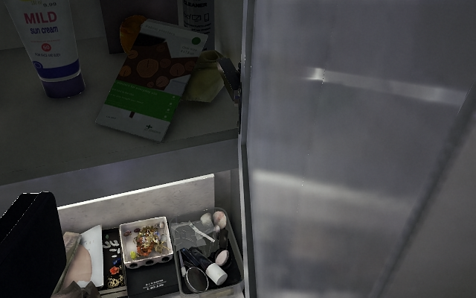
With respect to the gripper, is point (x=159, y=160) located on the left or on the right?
Left.
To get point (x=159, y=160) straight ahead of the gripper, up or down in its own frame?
Down.
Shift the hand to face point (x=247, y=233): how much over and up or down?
0.7 cm to the right and 19.1 cm down.
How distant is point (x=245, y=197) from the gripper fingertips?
33.5 cm.
